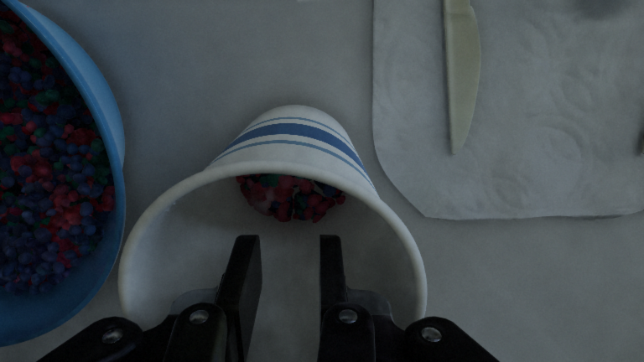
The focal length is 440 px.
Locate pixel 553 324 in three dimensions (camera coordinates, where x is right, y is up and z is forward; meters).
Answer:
(0.143, -0.089, 0.274)

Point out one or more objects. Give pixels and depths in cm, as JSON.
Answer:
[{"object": "blue bowl", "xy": [72, 294], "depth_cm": 20.0}]

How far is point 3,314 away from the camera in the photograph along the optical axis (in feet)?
0.686

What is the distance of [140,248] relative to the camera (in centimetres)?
12.4

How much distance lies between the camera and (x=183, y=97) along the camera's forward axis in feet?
0.713

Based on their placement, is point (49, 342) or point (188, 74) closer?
point (188, 74)

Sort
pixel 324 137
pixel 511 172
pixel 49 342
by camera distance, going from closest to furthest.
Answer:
pixel 324 137, pixel 511 172, pixel 49 342

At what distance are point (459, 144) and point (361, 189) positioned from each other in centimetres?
12.6

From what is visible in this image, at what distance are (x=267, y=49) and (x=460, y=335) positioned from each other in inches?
6.15

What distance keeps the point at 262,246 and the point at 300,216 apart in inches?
1.17

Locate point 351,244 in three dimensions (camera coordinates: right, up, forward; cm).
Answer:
(1.3, -2.8, 19.5)

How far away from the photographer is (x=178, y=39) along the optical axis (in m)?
0.206

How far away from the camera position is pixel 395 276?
14.6 cm

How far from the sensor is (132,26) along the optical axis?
0.204 m

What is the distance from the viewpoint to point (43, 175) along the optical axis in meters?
0.197

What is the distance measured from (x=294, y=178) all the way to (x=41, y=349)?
208 mm

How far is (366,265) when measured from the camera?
6.91 inches

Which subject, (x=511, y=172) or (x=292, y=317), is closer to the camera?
(x=292, y=317)
